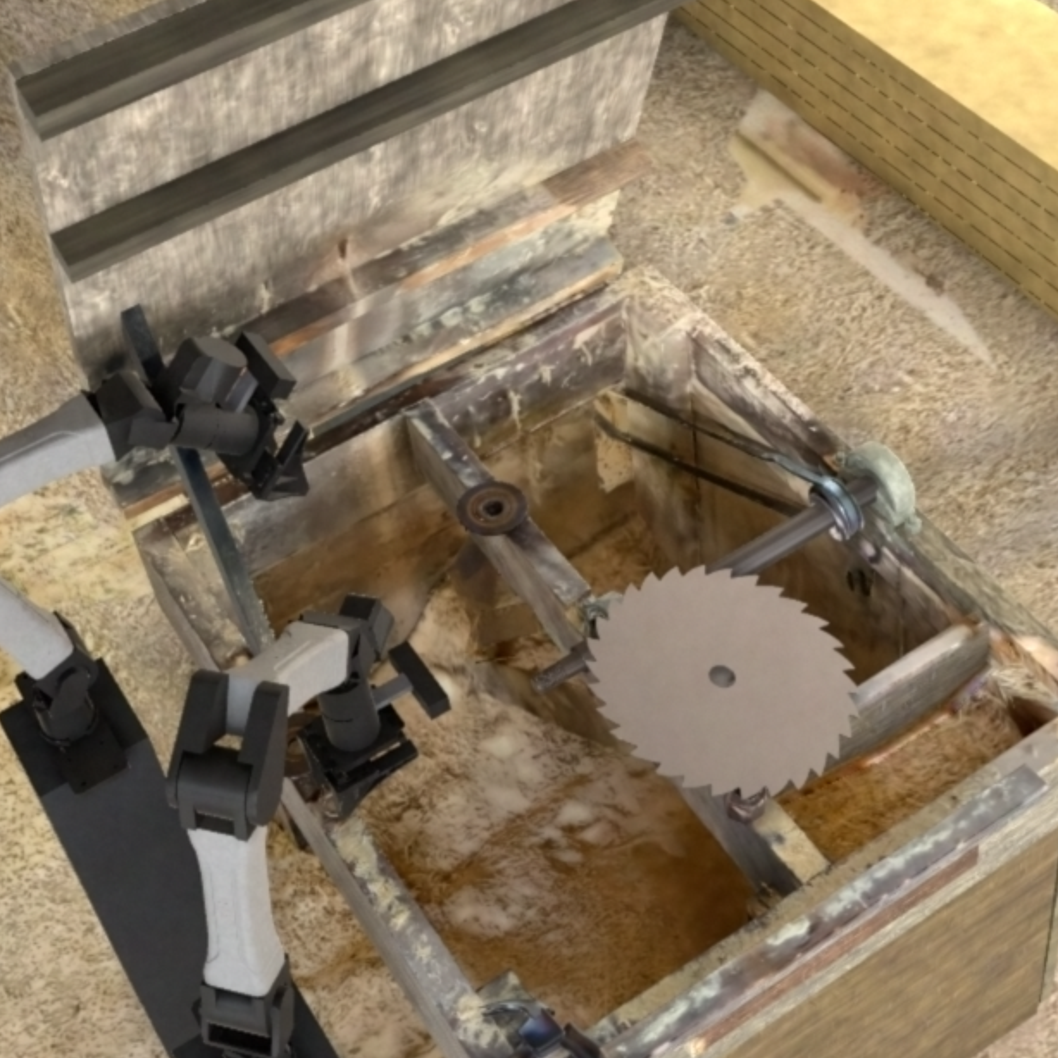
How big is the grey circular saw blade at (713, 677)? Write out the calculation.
Actual span ~ 29.5 cm
Edge pixels: (596, 619), (839, 740)
Span in pixels = sqrt((839 - 596)**2 + (740 - 619)**2) = 271 px
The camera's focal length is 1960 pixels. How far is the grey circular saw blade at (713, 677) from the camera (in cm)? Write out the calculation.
Depth = focal length * actual span / span in pixels = 1960 * 29.5 / 271 = 213.4 cm
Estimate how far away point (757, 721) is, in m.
2.14
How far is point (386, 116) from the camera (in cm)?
203.2
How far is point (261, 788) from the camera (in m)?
1.75
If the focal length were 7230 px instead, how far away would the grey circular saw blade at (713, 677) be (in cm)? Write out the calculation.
Depth = focal length * actual span / span in pixels = 7230 * 29.5 / 271 = 787.0 cm
